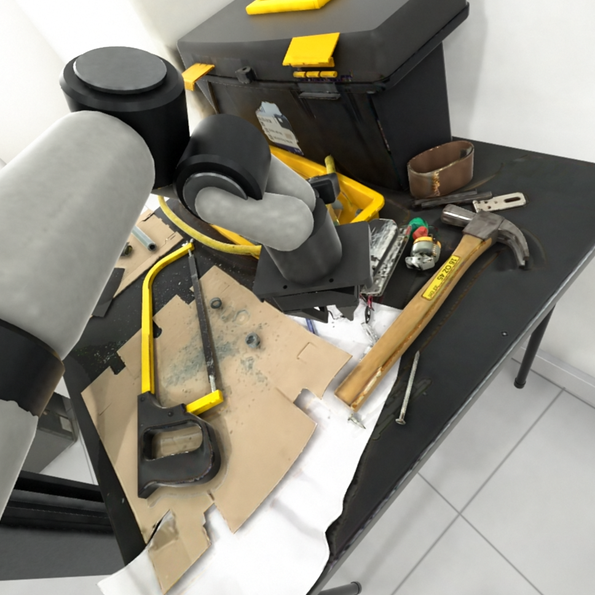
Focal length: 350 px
### distance from camera to the metal valve fitting located at (x=419, y=260)?
457 millimetres

### What's the range from the camera to the yellow hacksaw located at (x=185, y=474)?
399 millimetres

### Where along the depth axis is the yellow hose located at (x=198, y=235), counting from the camera?
618 millimetres

### Between the brown oval ring located at (x=452, y=167) and the yellow hacksaw located at (x=185, y=474), how far is it?
535 millimetres

